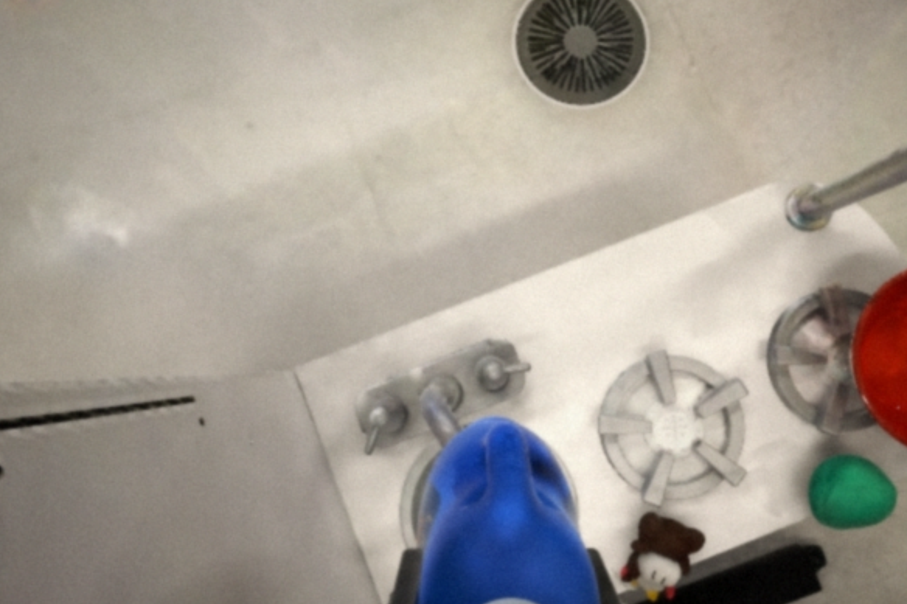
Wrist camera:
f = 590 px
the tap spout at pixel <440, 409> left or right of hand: left
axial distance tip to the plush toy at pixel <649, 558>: 324 mm
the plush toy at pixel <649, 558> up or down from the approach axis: down
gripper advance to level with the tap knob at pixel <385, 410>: 315 mm
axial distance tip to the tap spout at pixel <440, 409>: 228 mm
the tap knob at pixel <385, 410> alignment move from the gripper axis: 79 mm left; 24 mm down
